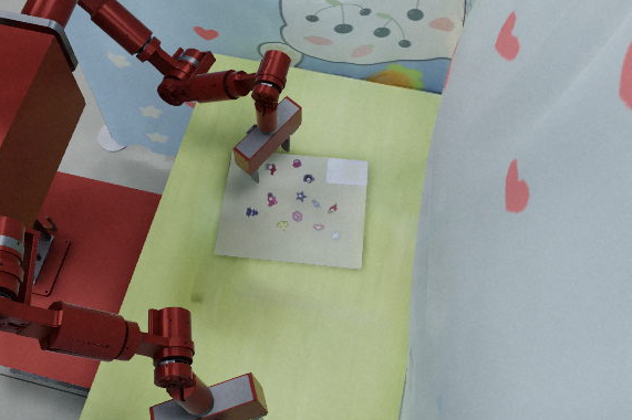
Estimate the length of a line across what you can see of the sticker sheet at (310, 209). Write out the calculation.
Physical span ≈ 31.9 cm
Opposite edges: (222, 201), (365, 215)
Apparent span = √((365 - 222)² + (215 - 201)²) = 144 px
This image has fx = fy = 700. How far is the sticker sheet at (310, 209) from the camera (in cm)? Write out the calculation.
Distance from the camera = focal length · physical span / apparent span = 700 · 31.9 / 144 = 155.1 cm
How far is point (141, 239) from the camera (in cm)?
202.9
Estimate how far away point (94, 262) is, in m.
1.995
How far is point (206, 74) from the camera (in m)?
1.401
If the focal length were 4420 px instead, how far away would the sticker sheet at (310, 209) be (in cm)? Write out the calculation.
Distance from the camera = focal length · physical span / apparent span = 4420 · 31.9 / 144 = 979.2 cm
